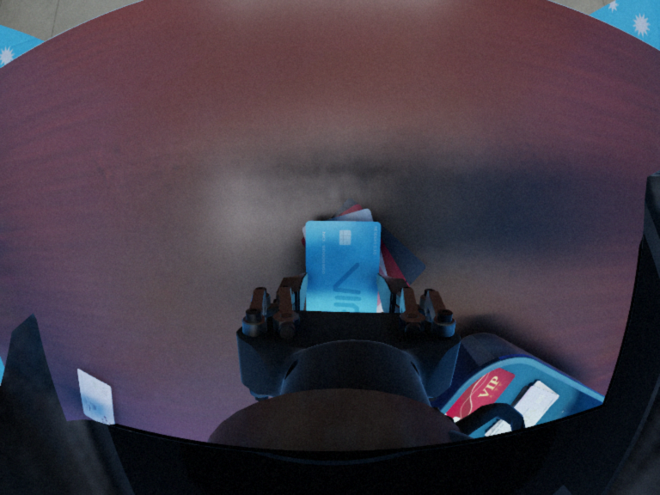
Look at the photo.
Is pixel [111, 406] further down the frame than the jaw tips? yes
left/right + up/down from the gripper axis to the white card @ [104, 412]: 29.7 centimeters to the left and 19.7 centimeters down
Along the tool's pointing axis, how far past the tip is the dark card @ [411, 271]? 2.0 centimeters
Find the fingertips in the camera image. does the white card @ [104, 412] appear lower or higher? lower
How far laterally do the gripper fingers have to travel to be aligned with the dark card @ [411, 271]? 5.7 centimeters to the right
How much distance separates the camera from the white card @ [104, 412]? 30.8 centimeters
